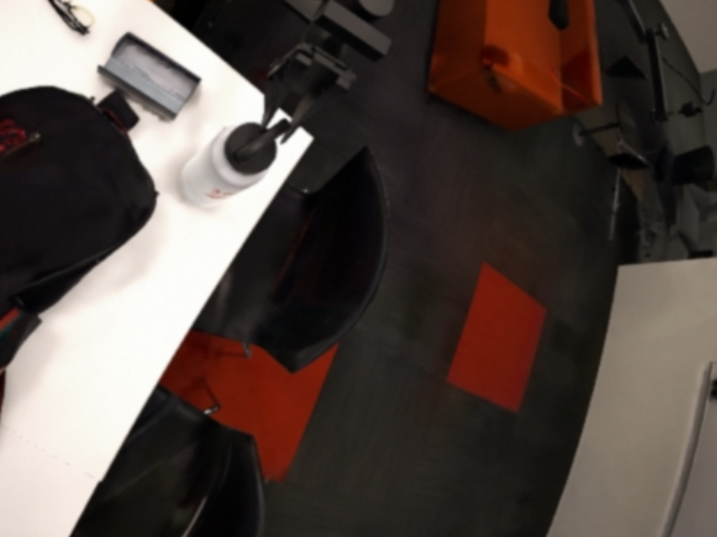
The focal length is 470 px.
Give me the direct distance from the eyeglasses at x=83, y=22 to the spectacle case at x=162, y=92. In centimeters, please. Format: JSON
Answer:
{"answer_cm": 20.0}
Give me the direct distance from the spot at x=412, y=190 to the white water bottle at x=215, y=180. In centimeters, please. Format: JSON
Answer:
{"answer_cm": 146.2}
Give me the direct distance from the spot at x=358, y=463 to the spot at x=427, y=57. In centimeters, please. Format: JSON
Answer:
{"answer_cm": 186.7}
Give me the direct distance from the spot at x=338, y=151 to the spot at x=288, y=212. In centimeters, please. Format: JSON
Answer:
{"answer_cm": 71.8}
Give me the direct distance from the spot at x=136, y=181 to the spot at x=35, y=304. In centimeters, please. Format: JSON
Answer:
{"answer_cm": 23.6}
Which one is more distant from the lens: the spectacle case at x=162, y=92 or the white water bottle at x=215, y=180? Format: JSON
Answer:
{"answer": "spectacle case"}
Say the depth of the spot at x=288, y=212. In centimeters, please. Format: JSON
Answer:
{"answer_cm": 117.4}
